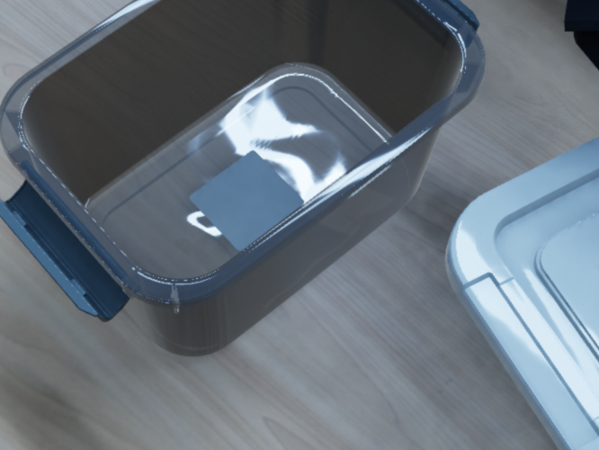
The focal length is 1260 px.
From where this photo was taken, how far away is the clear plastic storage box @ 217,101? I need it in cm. 79.8 centimeters
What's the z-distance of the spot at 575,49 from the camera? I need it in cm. 83.5 centimeters
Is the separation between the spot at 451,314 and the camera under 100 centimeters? yep
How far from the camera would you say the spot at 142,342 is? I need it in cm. 73.3 centimeters
